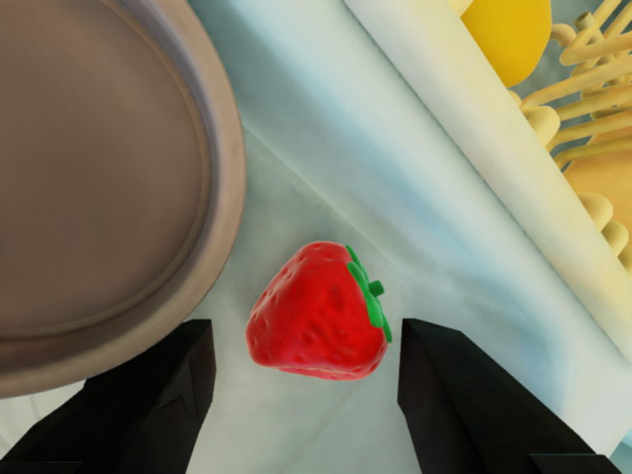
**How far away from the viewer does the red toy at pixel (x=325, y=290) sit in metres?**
0.068

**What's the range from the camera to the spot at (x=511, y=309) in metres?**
0.067

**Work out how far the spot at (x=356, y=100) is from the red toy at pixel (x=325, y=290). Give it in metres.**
0.042

